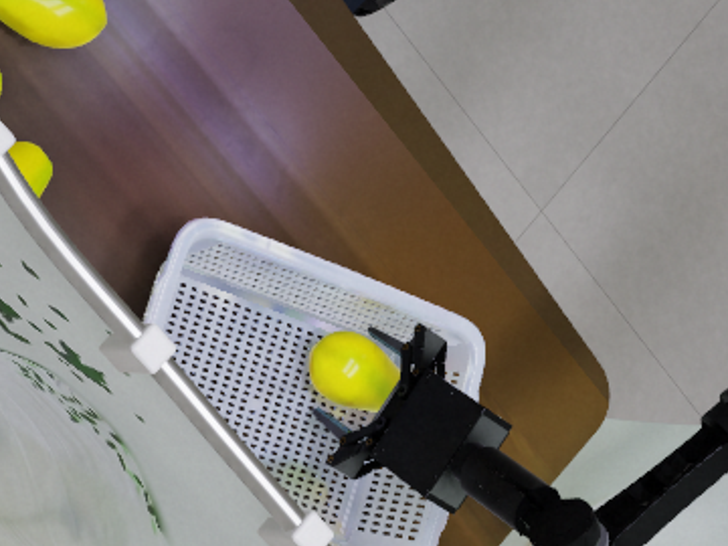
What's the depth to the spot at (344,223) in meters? About 2.12 meters.
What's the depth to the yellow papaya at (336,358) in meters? About 2.04 meters.
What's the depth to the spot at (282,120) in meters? About 2.09 meters.
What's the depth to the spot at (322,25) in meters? About 2.11 meters.
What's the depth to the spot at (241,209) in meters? About 2.06 meters.
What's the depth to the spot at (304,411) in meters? About 2.08 meters.
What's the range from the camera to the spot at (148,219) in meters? About 2.01 meters.
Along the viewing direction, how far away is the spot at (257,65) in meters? About 2.08 meters.
